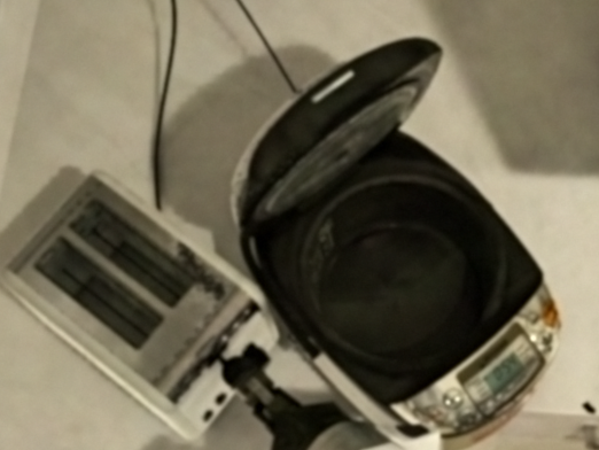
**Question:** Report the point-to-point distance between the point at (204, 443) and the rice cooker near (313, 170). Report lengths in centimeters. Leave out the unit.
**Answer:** 38

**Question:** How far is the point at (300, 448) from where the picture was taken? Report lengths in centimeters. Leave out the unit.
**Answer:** 90

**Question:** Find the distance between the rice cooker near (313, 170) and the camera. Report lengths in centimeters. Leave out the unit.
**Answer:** 100

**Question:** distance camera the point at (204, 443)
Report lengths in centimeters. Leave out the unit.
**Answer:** 121

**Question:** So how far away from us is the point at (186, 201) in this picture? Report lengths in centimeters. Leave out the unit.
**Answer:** 132

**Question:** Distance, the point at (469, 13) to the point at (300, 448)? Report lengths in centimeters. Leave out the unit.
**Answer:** 70

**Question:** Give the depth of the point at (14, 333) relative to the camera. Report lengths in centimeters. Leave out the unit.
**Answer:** 127

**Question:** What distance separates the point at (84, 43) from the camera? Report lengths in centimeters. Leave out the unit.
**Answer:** 141

